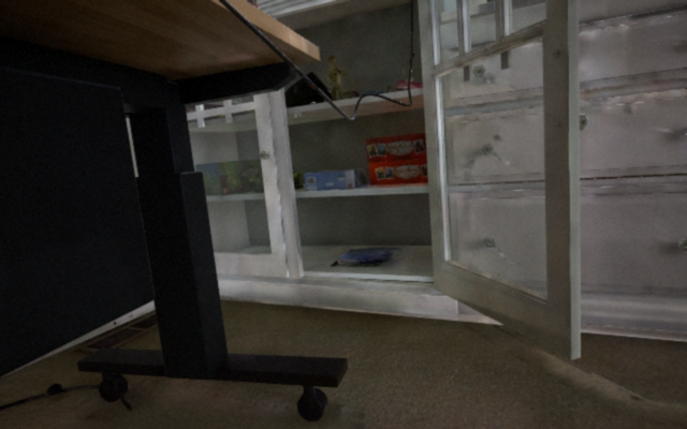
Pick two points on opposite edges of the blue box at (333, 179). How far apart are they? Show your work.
Real span ≈ 22.7 cm
Edge pixels: (304, 181), (370, 177)
Apparent span = √((370 - 304)² + (181 - 177)²) = 66 px
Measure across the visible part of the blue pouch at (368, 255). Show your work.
Real span ≈ 24.2 cm
Edge pixels: (338, 257), (403, 253)
Apparent span = √((403 - 338)² + (257 - 253)²) = 65 px
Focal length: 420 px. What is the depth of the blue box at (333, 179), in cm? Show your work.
Distance = focal length × real span / apparent span = 420 × 22.7 / 66 = 144.5 cm
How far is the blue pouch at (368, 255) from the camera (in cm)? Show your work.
Distance = focal length × real span / apparent span = 420 × 24.2 / 65 = 156.4 cm
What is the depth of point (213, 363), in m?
0.836
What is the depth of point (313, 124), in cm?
182.0
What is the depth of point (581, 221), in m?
1.052
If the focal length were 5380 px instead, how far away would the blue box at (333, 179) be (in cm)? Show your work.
Distance = focal length × real span / apparent span = 5380 × 22.7 / 66 = 1850.4 cm
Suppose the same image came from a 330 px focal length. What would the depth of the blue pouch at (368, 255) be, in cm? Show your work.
Distance = focal length × real span / apparent span = 330 × 24.2 / 65 = 122.9 cm
